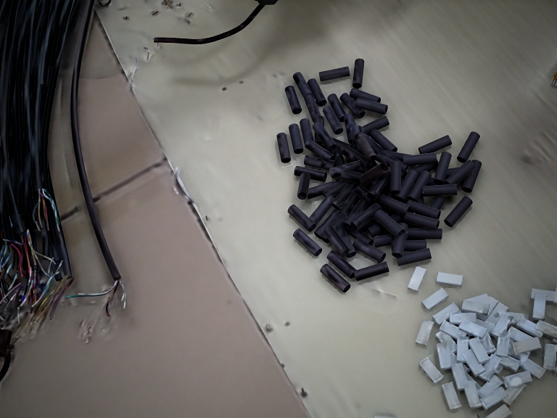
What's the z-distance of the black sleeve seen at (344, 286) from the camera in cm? 58.1cm
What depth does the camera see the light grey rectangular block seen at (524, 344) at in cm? 54.0cm
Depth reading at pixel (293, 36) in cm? 69.2cm
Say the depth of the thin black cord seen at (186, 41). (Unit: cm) 65.3cm
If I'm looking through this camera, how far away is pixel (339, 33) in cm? 68.5cm
